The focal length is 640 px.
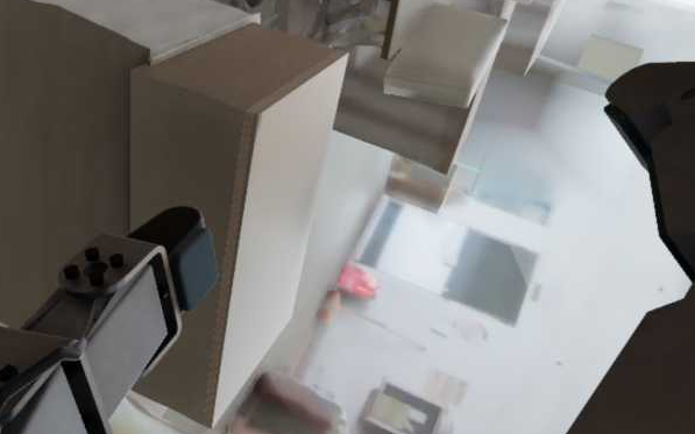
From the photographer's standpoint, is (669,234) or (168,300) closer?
(669,234)

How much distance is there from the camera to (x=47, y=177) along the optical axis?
1.719 feet

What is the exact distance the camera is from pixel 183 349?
543mm

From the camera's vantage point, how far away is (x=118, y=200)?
1.659ft

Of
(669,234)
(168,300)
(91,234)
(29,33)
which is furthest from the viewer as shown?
(91,234)

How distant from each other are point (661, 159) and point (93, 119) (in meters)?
0.44

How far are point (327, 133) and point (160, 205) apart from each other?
0.584 ft

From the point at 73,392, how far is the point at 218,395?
0.42 meters

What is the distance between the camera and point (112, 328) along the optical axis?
161mm

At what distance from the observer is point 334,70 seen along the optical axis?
0.54 meters

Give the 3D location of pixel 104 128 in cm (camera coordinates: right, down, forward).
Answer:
(-18.5, -6.7, 48.4)

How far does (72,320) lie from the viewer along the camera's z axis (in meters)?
0.16

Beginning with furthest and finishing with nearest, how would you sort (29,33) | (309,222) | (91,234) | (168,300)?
(309,222)
(91,234)
(29,33)
(168,300)

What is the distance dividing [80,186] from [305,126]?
0.616ft

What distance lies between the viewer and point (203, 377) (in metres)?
0.55

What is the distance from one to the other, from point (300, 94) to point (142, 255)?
0.32 m

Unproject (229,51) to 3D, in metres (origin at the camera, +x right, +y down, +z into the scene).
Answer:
(-0.093, -0.130, 0.503)

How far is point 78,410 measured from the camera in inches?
6.26

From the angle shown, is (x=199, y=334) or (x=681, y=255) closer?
(x=681, y=255)

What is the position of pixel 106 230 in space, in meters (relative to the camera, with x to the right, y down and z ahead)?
(-0.198, 0.011, 0.524)

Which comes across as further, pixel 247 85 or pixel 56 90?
pixel 56 90

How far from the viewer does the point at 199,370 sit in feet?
1.79

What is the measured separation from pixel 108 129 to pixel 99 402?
1.199ft
